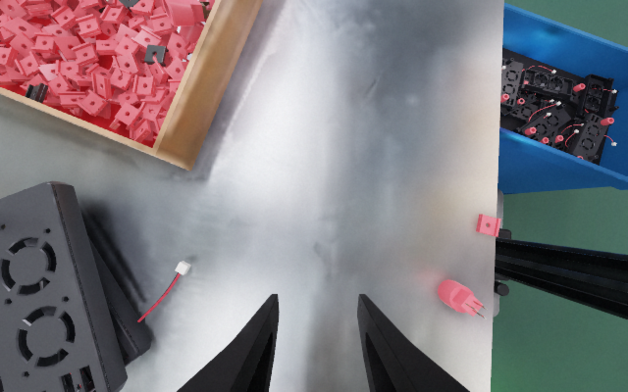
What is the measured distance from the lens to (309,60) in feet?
0.527

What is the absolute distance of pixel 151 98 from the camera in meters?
0.145

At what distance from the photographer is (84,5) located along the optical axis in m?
0.149

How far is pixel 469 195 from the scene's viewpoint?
150 mm

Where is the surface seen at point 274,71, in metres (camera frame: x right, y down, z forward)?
(-0.033, -0.102, 0.160)

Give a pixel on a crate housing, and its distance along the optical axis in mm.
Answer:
(587, 94), 565 mm

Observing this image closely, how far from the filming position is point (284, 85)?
159 millimetres

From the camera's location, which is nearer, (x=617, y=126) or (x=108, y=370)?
(x=108, y=370)

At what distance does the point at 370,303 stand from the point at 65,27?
11.14 inches

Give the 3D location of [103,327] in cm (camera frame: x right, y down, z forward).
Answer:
(-12.9, 8.1, 11.9)

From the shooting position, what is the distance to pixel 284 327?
142 mm

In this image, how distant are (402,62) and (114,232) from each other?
264mm

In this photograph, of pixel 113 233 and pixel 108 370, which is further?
pixel 113 233

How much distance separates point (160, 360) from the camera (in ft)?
0.461

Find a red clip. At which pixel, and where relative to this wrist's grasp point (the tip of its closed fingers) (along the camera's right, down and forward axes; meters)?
[84,21], offset (-0.177, -0.186, 0.054)

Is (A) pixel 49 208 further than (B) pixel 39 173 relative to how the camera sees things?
No

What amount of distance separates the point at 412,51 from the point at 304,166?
0.131m

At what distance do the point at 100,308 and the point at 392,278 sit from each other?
0.634ft

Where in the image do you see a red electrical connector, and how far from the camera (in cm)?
(465, 298), 12.3 cm

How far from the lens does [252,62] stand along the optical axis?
16.1cm
